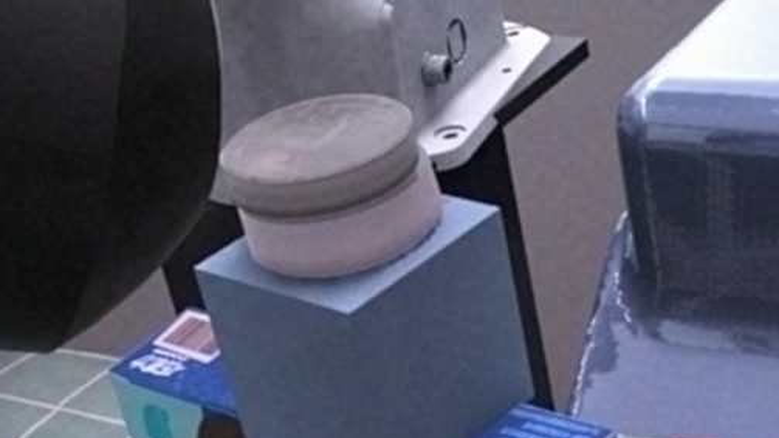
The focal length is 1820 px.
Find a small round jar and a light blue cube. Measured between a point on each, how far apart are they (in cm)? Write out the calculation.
Small round jar: at (363, 153), depth: about 54.3 cm
Light blue cube: at (312, 378), depth: about 57.3 cm
Gap across the image: about 6.8 cm
Depth gap = 57.3 - 54.3 = 3.0 cm
Distance = sqrt(gap across the image^2 + depth gap^2) = sqrt(6.8^2 + 3.0^2) = 7.4 cm
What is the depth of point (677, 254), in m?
0.93
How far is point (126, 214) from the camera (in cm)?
30.6
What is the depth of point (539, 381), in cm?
107.0
